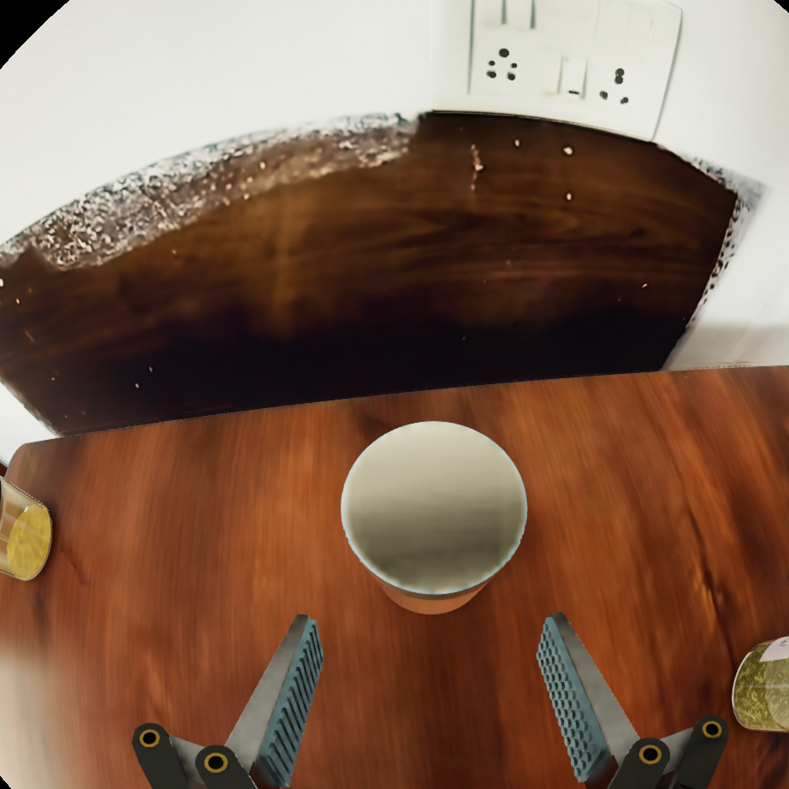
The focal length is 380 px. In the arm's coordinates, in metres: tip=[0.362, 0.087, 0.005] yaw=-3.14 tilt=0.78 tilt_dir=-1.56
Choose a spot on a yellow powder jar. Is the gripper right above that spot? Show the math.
Yellow powder jar: pixel (26, 516)
Spot straight below the gripper: (428, 630)
Error right in the image ≈ -0.367 m
Error up in the image ≈ 0.031 m
Image right, in the arm's axes = (cos(yaw), sin(yaw)) = (cos(-3.14), sin(-3.14)) = (-1.000, -0.002)
Image up, in the arm's axes = (-sin(yaw), cos(yaw)) = (0.002, -1.000)
Move = error right × image right + error up × image up = -0.367 × (-1.000, -0.002) + 0.031 × (0.002, -1.000) = (0.367, -0.030) m
Target = tip + move = (0.362, 0.087) + (0.367, -0.030) = (0.729, 0.057) m
Distance to move = √(0.367² + (-0.030)²) = 0.368 m
Lined up (within 0.02 m)? 0.368 ≥ 0.02, so no
